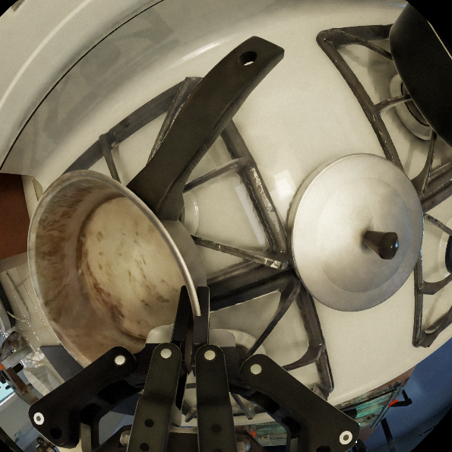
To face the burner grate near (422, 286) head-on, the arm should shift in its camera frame down.
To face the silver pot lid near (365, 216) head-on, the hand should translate 0.145 m right and 0.027 m up.
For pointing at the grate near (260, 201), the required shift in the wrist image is up.
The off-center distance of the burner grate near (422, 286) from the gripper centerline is 0.276 m right.
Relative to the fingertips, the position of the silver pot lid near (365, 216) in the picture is higher.
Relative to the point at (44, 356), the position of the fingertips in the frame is higher.
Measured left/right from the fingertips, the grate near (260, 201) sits 0.055 m right.
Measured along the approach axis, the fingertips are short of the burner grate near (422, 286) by 0.017 m.
